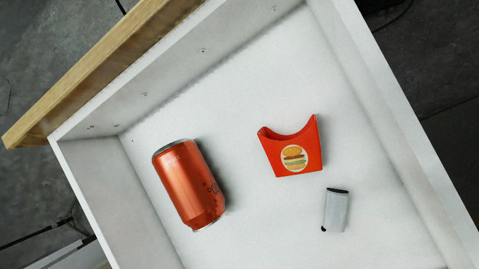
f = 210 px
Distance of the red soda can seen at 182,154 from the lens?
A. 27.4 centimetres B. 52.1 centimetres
A.
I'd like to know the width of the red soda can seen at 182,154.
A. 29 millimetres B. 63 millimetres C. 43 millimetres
B.
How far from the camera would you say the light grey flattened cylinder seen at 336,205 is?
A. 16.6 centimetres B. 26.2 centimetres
B.
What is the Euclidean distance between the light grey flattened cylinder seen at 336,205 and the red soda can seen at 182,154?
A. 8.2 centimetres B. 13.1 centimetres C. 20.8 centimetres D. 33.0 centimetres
C.
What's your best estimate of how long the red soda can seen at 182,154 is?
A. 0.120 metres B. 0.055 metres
A.
